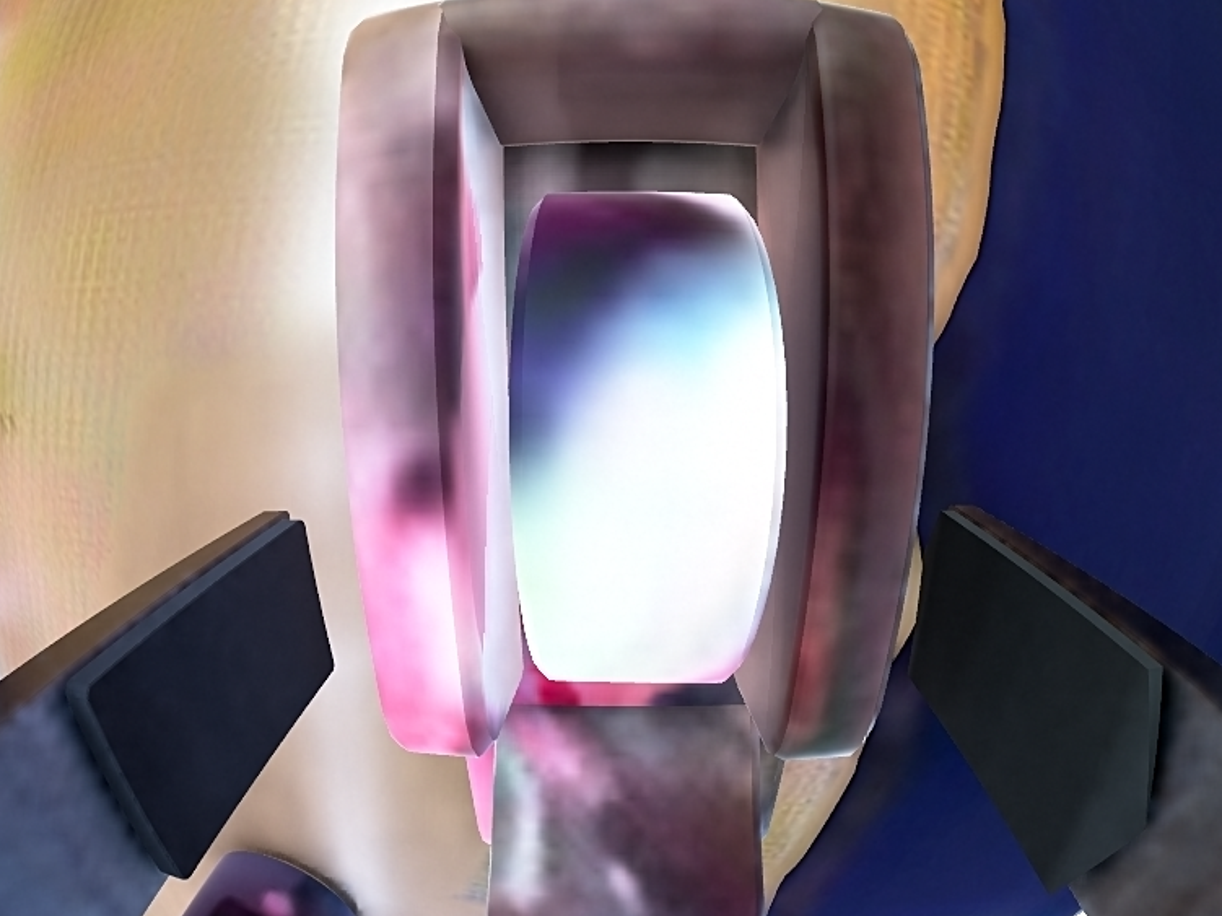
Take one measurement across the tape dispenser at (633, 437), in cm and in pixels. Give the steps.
Real size ≈ 1.7 cm
Endpoints: (509, 437), (785, 437)
Size in the image = 785 - 509 = 276 px
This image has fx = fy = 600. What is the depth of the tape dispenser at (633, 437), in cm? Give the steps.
Depth = focal length · real size / size in the image = 600 · 1.7 / 276 = 3.7 cm
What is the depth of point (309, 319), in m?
0.105
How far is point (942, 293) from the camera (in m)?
0.096
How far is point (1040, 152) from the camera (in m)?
0.080
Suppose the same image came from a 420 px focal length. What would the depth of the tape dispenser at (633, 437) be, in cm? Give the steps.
Depth = focal length · real size / size in the image = 420 · 1.7 / 276 = 2.6 cm
